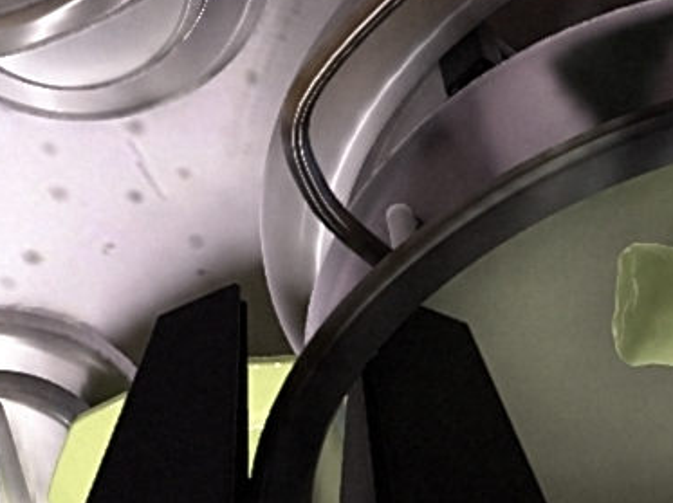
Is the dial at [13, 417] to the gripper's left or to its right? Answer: left
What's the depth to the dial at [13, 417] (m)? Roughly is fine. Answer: 0.20m
